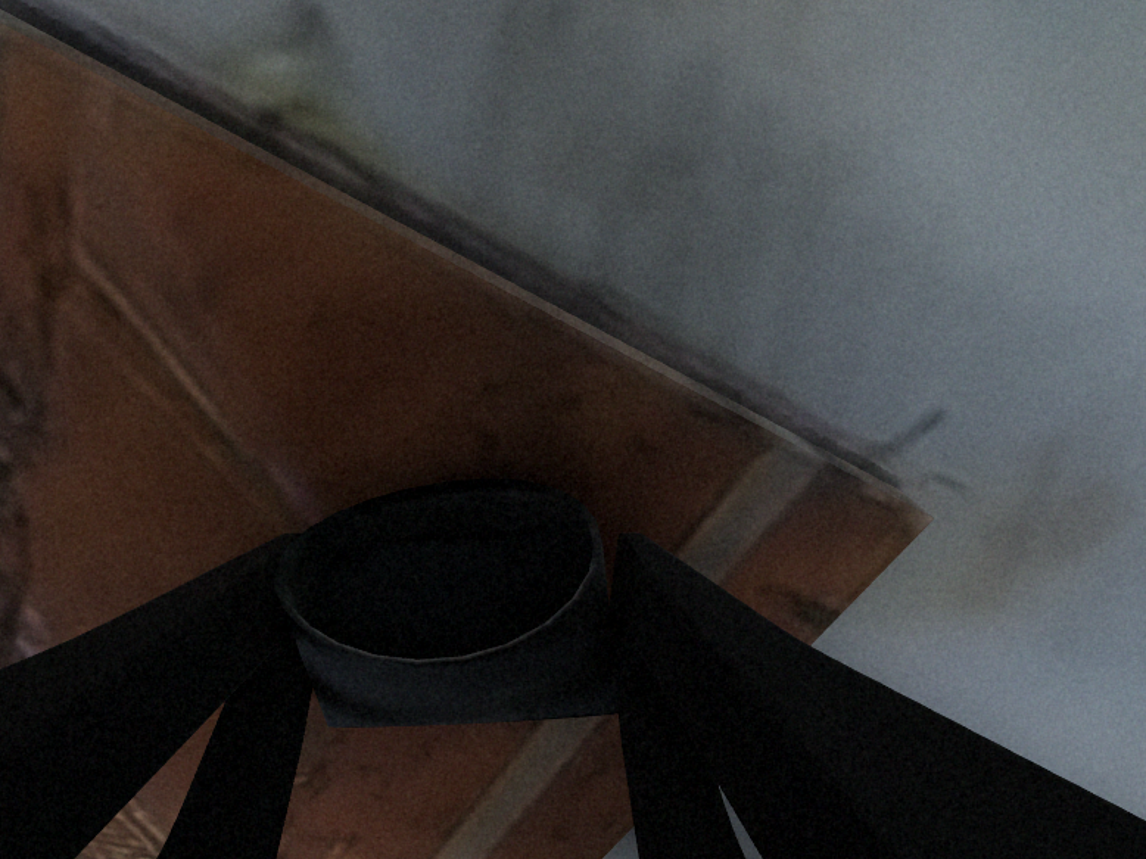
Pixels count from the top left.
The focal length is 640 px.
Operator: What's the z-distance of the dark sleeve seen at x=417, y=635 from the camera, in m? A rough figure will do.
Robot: Its depth is about 0.08 metres.
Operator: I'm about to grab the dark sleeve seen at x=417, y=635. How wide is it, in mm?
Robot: That'd be about 33 millimetres.
